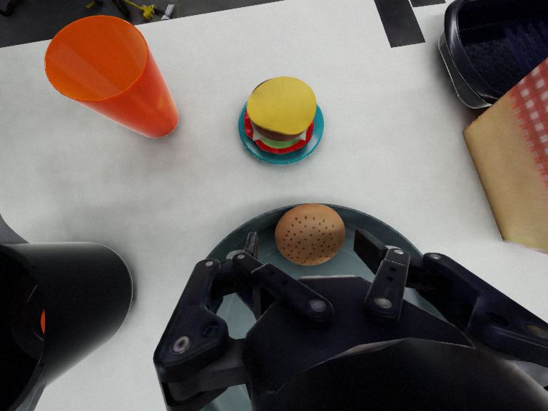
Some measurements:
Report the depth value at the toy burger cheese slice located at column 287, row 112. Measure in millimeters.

Roughly 173 mm from the viewpoint.

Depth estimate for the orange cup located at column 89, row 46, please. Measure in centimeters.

Looks like 15.9 cm.

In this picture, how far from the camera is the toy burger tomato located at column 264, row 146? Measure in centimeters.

Close to 19.5 cm.

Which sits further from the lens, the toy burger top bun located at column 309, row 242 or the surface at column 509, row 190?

That would be the surface at column 509, row 190.

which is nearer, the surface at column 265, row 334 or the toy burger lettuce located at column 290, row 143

The surface at column 265, row 334, by the look of it.

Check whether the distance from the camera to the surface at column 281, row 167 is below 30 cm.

yes

